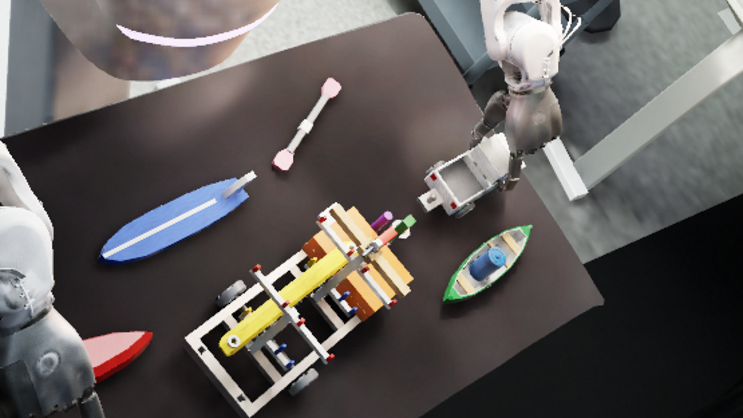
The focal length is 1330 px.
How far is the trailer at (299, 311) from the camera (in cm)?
169.5
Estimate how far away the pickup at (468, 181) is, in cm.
214.0
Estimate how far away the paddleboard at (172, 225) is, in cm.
189.5
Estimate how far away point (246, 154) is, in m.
1.957
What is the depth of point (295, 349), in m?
1.836
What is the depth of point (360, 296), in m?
1.854
